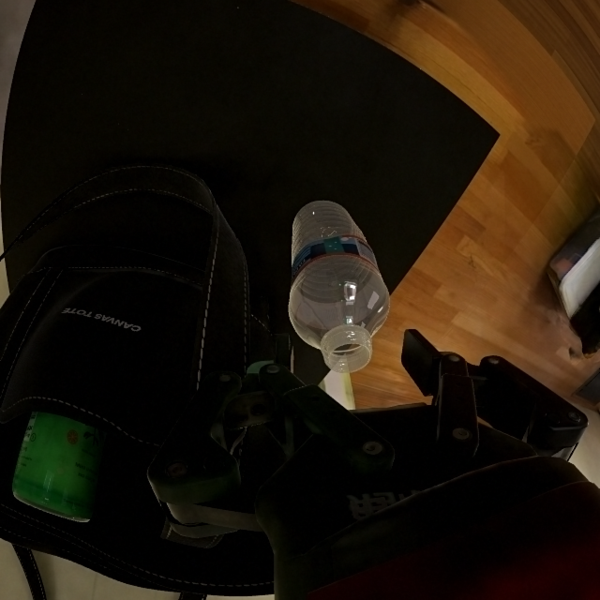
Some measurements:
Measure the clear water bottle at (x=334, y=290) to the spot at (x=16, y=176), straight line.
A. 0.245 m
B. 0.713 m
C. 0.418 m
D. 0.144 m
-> C. 0.418 m
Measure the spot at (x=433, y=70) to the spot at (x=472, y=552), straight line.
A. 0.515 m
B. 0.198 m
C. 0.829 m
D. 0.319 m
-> C. 0.829 m
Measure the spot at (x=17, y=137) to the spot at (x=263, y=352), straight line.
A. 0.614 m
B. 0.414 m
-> B. 0.414 m
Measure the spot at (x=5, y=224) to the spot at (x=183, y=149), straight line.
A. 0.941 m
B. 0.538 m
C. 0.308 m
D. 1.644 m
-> C. 0.308 m
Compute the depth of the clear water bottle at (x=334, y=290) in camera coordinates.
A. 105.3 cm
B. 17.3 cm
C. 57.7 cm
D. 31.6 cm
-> B. 17.3 cm
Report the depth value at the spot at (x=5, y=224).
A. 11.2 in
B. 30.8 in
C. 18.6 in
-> A. 11.2 in
